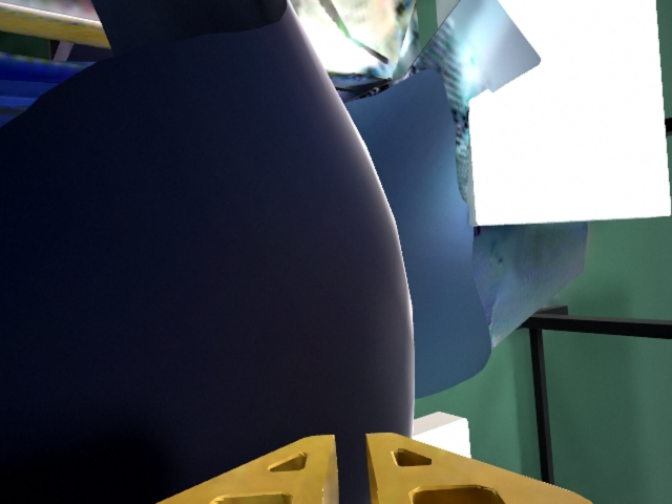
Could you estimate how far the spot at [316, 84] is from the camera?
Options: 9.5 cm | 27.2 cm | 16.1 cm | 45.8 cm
16.1 cm
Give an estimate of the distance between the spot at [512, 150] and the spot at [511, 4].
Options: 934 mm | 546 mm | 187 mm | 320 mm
187 mm
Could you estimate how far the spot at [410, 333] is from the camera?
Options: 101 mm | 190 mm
190 mm
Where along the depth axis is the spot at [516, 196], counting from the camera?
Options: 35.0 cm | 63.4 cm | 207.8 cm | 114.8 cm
63.4 cm
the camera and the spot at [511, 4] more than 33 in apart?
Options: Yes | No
No
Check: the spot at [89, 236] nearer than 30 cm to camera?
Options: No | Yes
Yes
